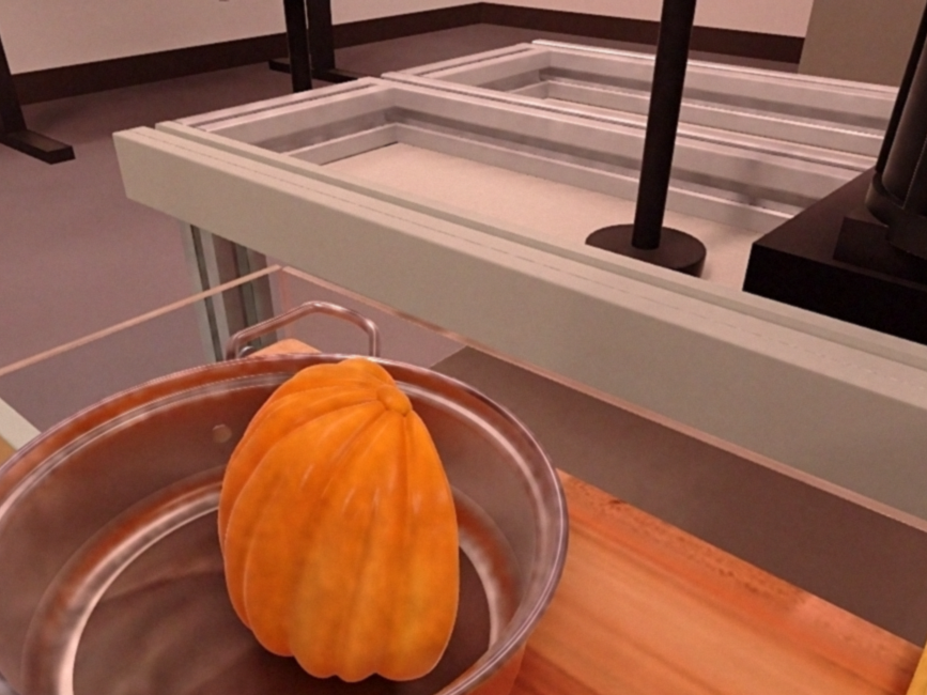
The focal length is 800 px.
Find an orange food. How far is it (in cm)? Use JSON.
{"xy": [318, 576], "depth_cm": 11.4}
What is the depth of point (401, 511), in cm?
11.4
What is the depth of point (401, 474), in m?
0.117
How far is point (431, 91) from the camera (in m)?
0.564
